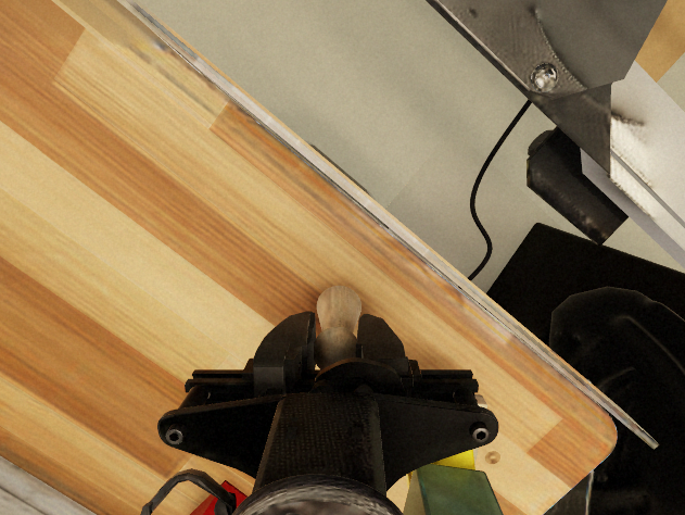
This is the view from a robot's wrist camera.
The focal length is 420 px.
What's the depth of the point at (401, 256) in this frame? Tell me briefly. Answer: Estimated at 21.8cm.
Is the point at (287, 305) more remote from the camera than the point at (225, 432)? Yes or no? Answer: Yes
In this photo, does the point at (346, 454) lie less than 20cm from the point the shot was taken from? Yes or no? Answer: Yes
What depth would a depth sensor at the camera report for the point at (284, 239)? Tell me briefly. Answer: Estimated at 21.7cm.
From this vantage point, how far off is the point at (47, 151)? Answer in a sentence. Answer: The depth is 20.8cm.
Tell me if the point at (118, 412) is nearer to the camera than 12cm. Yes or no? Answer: No
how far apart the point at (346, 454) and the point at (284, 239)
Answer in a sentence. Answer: I'd say 13.4cm.
